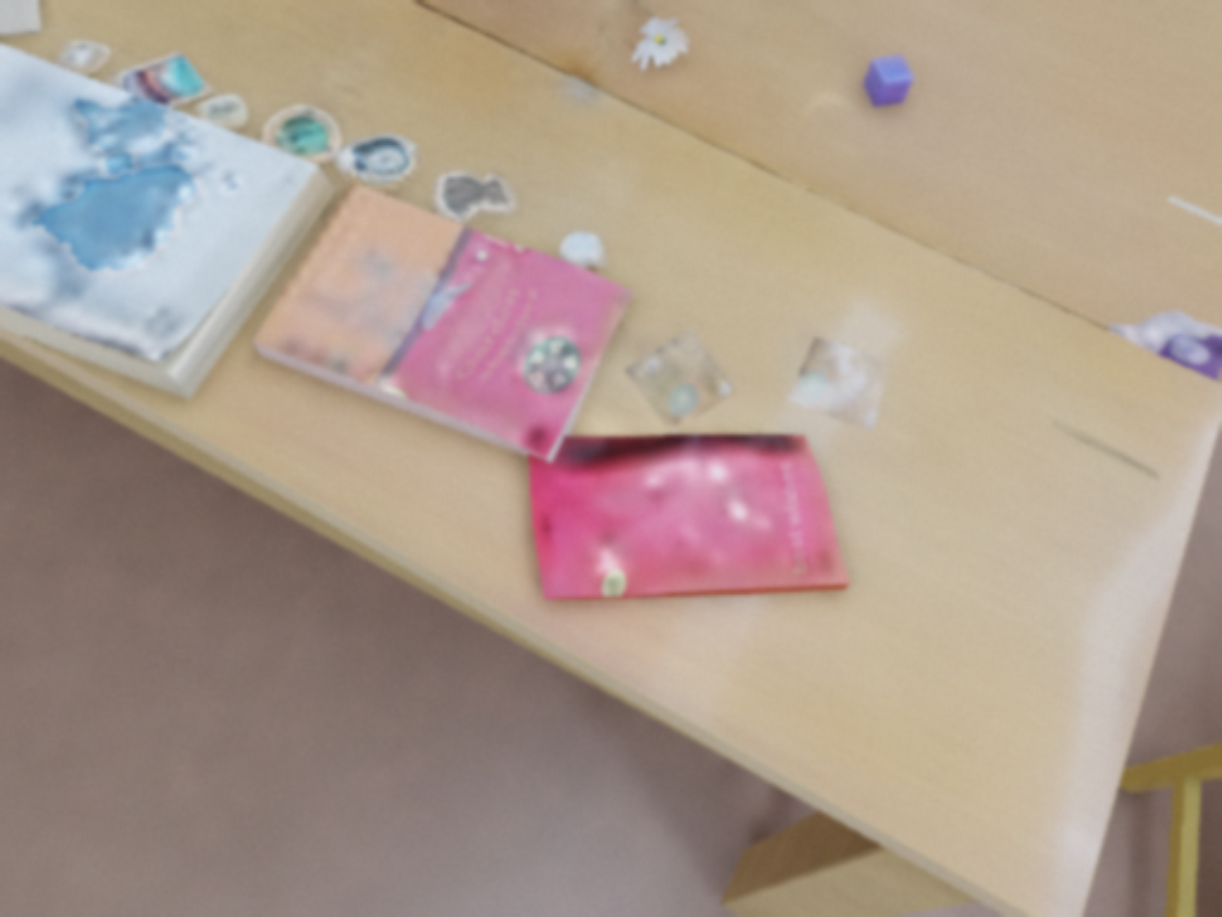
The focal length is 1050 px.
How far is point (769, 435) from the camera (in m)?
0.757
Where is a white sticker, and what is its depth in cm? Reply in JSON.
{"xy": [593, 251], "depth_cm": 81.8}
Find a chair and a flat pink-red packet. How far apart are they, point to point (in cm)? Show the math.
Chair: at (1182, 808), depth ≈ 126.8 cm
Flat pink-red packet: at (698, 543), depth ≈ 70.8 cm
Gap across the image ≈ 73.0 cm
Depth gap = 126.8 - 70.8 = 56.0 cm
Straight-line distance = sqrt(gap across the image^2 + depth gap^2) = sqrt(73.0^2 + 56.0^2) = 92.0 cm
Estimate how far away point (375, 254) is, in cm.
77.7
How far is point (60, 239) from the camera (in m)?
0.738
